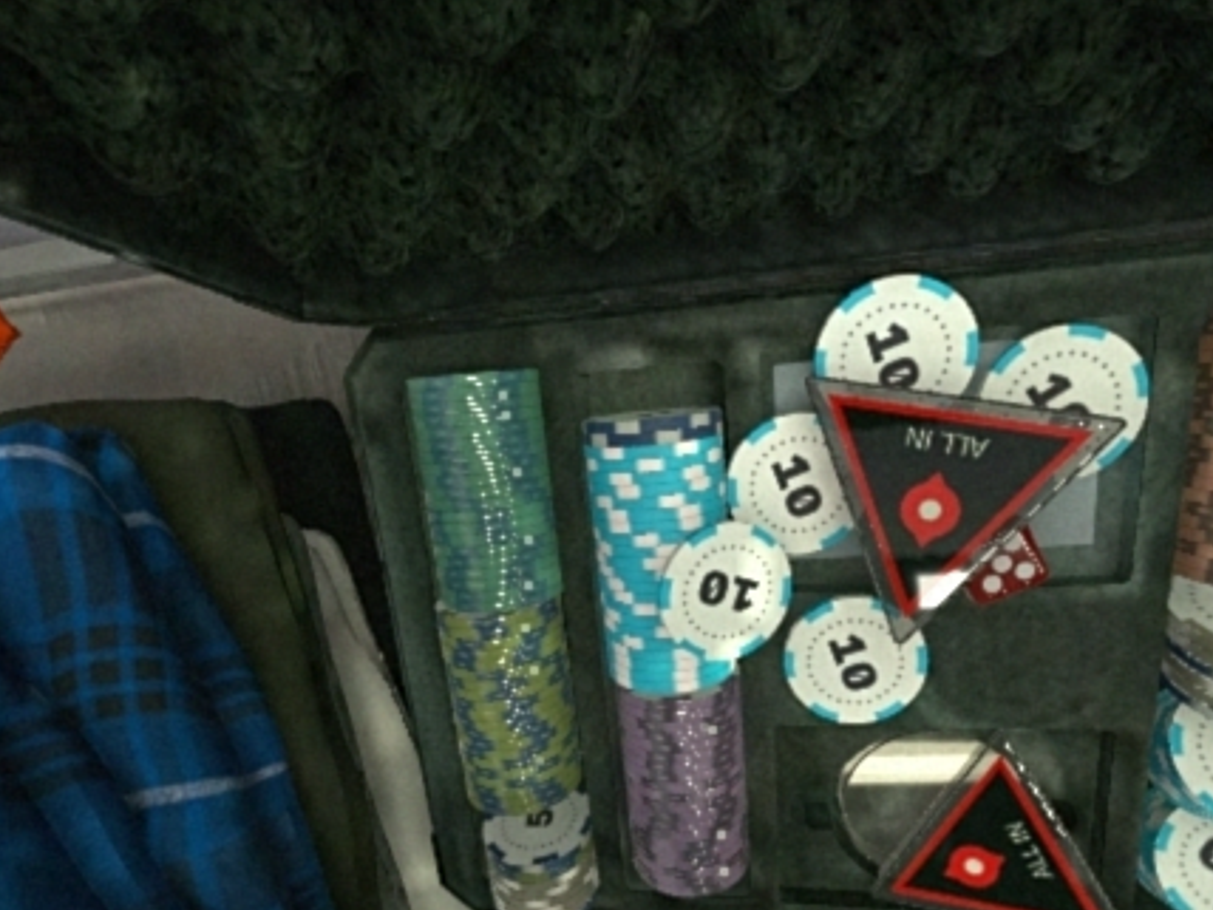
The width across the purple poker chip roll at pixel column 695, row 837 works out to 3.7 cm.
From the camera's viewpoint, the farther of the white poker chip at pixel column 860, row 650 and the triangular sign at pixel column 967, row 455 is the white poker chip.
